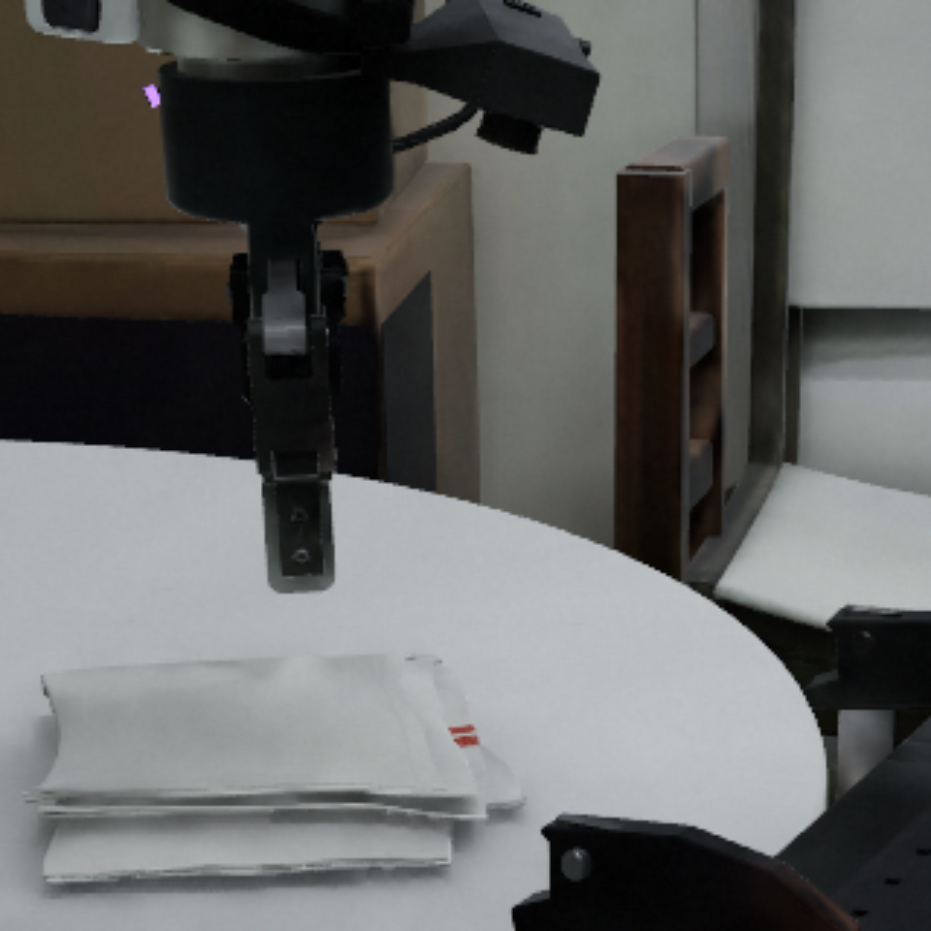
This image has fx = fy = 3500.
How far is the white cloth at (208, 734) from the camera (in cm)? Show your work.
True span ≈ 15.1 cm
Endpoints: (58, 733), (476, 736)
Apparent span = sqrt((476 - 58)^2 + (736 - 733)^2) = 418 px
Distance = focal length * true span / apparent span = 3500 * 15.1 / 418 = 126.4 cm
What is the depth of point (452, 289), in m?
2.366
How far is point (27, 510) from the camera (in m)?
1.611
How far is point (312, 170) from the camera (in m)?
1.109
